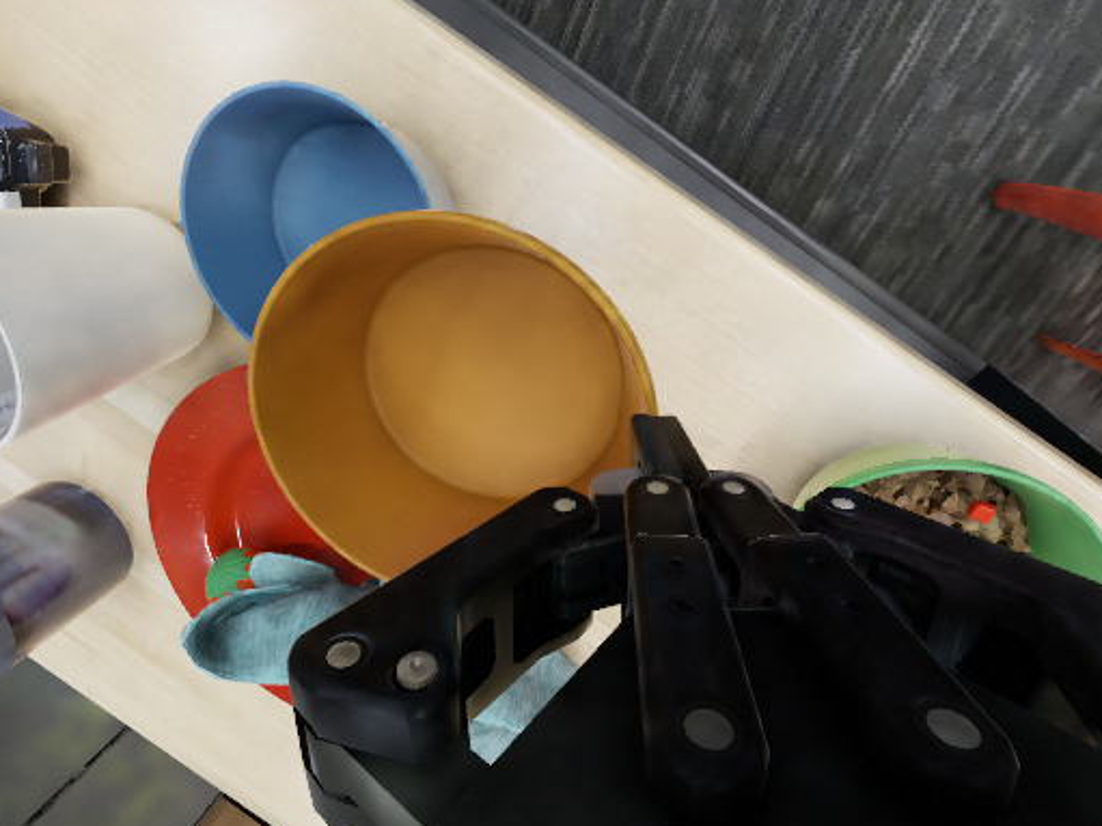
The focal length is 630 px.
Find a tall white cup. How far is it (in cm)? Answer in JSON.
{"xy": [54, 318], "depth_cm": 24.9}
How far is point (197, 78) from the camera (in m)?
0.299
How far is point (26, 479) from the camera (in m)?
0.442
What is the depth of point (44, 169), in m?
0.312
